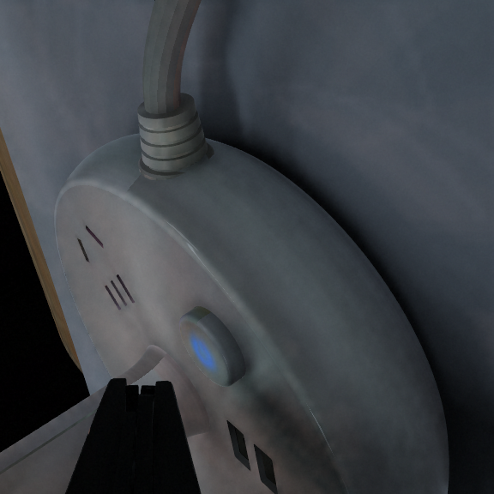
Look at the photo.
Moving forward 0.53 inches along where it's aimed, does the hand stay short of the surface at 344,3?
Yep
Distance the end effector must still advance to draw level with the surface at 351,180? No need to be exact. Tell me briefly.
About 1 inch along the axis.
